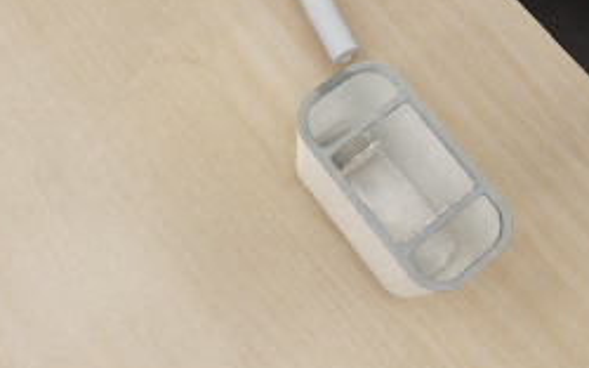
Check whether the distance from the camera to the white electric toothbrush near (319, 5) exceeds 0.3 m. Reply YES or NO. YES
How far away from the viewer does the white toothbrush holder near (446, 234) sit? about 0.467 m
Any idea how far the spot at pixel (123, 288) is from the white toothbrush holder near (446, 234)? about 0.246 m
